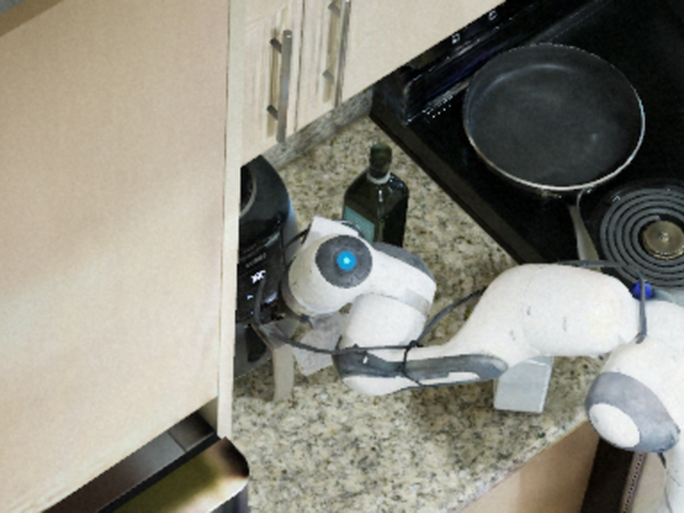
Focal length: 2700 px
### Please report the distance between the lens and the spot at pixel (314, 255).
3.36 m

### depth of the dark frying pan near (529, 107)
4.09 m

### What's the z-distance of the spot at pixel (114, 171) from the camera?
2.37 m

